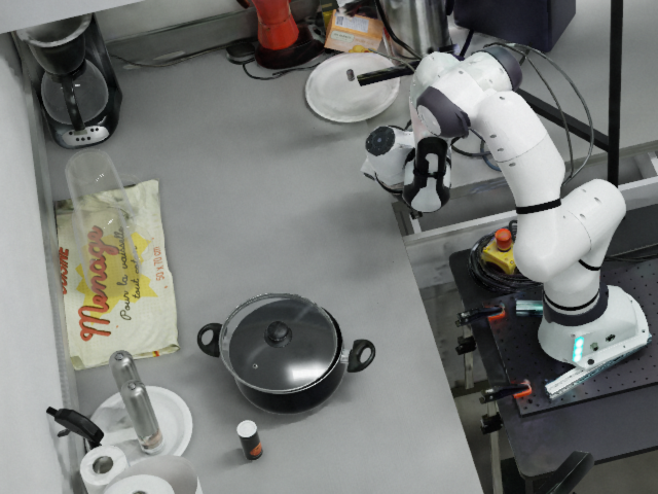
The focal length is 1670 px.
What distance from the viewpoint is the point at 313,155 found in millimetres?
3972

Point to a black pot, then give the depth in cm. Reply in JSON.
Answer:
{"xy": [296, 404], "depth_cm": 345.7}

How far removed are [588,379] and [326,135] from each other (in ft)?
3.167

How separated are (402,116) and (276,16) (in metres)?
0.397

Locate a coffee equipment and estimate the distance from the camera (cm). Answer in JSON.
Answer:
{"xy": [68, 102], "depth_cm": 396.6}

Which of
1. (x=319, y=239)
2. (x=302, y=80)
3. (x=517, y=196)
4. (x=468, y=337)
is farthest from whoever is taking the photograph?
(x=302, y=80)

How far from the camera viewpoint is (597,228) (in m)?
3.162

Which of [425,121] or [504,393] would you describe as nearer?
[425,121]

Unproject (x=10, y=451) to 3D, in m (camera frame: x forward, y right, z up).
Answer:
(2.763, -0.526, -0.337)

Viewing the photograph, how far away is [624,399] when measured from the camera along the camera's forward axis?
133.41 inches

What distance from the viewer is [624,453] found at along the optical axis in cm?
330.9

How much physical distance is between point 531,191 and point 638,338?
0.484 m

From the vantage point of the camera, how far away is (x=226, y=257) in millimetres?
3806

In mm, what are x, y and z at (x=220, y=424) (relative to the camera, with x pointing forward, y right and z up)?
(3521, -228, -373)

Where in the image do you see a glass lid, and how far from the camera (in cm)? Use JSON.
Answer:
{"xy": [287, 355], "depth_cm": 345.4}

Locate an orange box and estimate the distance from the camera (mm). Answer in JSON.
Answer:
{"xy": [356, 30], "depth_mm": 4085}

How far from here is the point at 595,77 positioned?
402.1 cm

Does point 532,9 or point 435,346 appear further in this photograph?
point 532,9

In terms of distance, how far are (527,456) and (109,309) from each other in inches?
40.13

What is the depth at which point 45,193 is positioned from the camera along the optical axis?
3.884 metres

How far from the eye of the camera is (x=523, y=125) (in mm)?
3089
